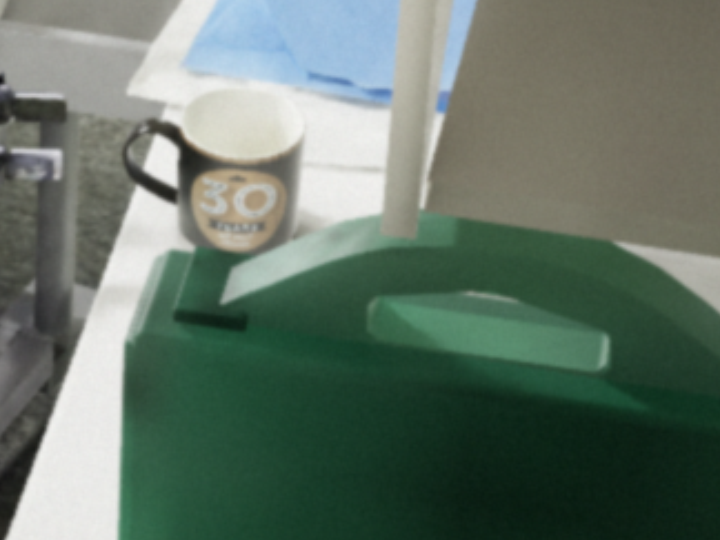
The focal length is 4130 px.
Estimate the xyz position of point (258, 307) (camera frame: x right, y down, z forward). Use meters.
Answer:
(-0.049, 0.018, 1.991)

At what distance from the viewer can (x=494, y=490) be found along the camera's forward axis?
200.4cm

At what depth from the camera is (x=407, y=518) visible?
79.68 inches

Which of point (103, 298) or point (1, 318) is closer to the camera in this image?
point (103, 298)

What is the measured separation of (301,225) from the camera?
300.3 cm

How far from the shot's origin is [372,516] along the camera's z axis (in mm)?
2027

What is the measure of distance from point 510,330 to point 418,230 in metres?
0.08

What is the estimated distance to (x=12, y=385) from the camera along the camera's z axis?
4.08m

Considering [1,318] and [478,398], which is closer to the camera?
[478,398]

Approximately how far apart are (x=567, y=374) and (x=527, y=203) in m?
0.10

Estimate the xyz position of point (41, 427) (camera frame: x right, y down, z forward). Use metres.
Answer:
(-0.325, 0.161, 4.207)

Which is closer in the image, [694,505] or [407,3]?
[407,3]

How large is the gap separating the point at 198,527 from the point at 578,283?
0.795 feet

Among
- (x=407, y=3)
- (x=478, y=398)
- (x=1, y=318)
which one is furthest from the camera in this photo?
(x=1, y=318)

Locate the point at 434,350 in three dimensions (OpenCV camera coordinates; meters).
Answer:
(0.036, 0.039, 1.990)

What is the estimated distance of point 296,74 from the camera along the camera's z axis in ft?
10.29

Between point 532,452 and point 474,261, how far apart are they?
10.2 centimetres

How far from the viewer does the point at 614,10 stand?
2.02m

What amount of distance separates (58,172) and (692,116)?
3.390 feet

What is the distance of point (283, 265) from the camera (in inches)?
78.38

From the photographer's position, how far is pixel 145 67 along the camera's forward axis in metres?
3.13

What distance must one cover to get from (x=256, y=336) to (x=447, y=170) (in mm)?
147

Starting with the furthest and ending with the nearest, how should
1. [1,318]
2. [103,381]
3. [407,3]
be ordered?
[1,318]
[103,381]
[407,3]
